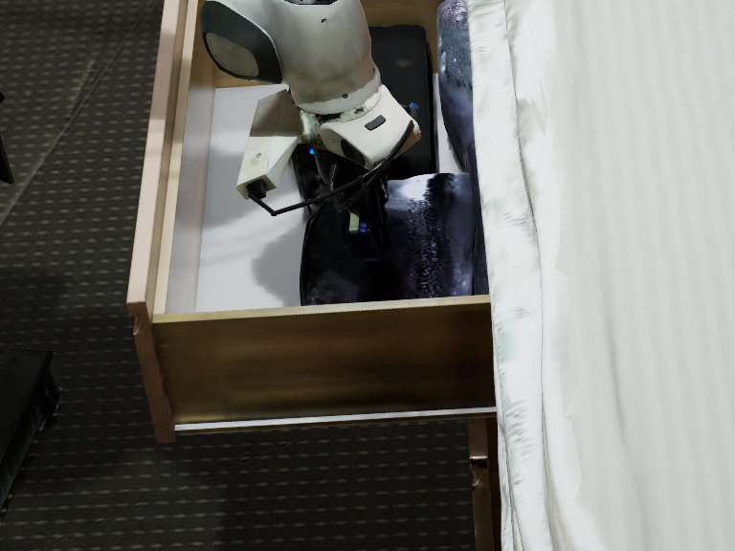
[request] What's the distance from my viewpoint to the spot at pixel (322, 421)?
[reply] The spot at pixel (322, 421) has a depth from the camera of 205 centimeters.
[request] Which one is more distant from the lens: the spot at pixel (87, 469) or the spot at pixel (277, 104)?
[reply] Checking the spot at pixel (87, 469) against the spot at pixel (277, 104), the farther from the camera turns out to be the spot at pixel (87, 469).
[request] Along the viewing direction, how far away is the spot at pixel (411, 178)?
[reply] The spot at pixel (411, 178) sits 222 centimeters from the camera.
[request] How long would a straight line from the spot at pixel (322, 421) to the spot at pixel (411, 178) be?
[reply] The spot at pixel (322, 421) and the spot at pixel (411, 178) are 32 centimeters apart.
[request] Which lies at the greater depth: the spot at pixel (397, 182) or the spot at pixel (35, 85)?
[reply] Given the spot at pixel (397, 182) and the spot at pixel (35, 85), the farther one from the lens is the spot at pixel (35, 85).
